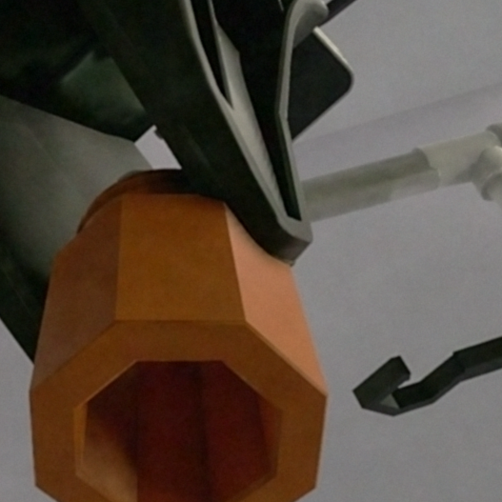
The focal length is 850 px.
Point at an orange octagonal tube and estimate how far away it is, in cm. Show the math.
Pixel: (201, 357)
Opposite edges: (35, 357), (316, 357)
Apparent size = 316 − 35 = 281 px
True size ≈ 3.2 cm
Depth = focal length × true size / apparent size = 850 × 3.2 / 281 = 9.7 cm
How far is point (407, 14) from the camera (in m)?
0.889
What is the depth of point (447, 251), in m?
0.828
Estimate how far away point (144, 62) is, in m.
0.123
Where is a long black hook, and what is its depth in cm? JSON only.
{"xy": [488, 356], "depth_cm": 37.3}
